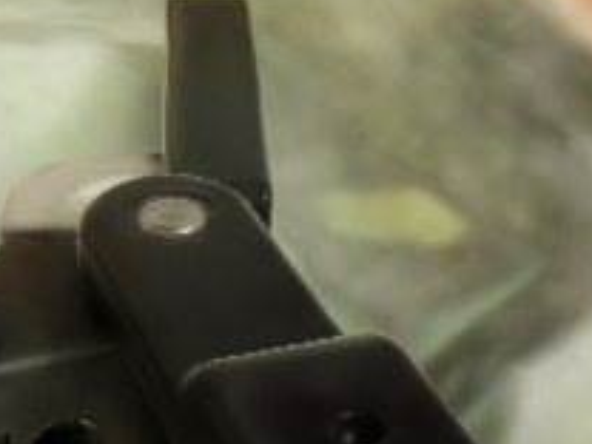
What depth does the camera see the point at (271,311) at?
11.2 centimeters
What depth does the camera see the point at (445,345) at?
15.1 centimeters
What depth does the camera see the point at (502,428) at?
14.8 centimeters
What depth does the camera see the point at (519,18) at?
15.2 centimeters
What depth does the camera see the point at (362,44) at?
16.2 centimeters
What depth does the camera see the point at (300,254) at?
15.9 centimeters
